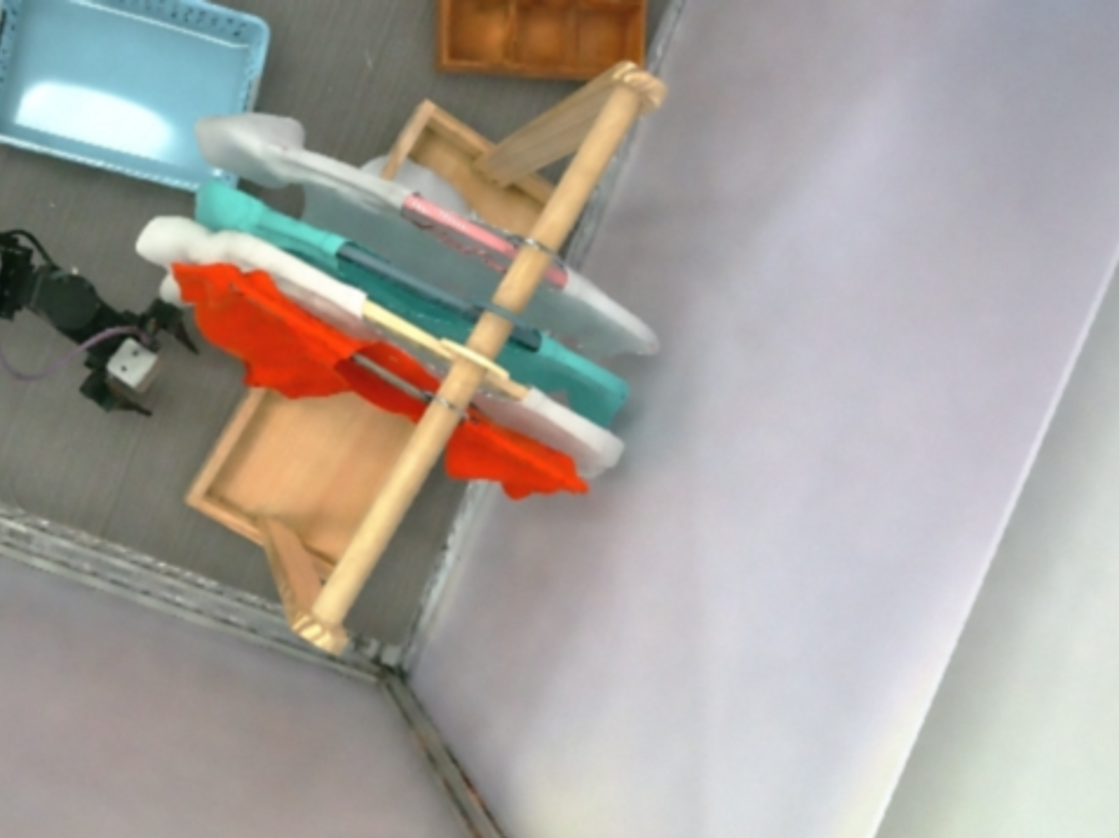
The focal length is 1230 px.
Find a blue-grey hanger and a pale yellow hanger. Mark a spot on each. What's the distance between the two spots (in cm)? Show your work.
Blue-grey hanger: at (472, 311), depth ~ 107.7 cm
Pale yellow hanger: at (446, 353), depth ~ 108.9 cm
Difference in the image plane ~ 4.3 cm
Depth difference = 108.9 - 107.7 = 1.2 cm
Distance = sqrt(difference in the image plane**2 + depth difference**2) = sqrt(4.3**2 + 1.2**2) = 4.5 cm
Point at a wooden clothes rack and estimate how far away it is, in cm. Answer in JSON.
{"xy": [282, 465], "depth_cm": 155.3}
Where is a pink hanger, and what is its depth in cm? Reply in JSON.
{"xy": [463, 226], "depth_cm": 107.5}
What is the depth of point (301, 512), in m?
1.56
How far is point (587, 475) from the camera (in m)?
1.27
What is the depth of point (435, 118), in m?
1.50
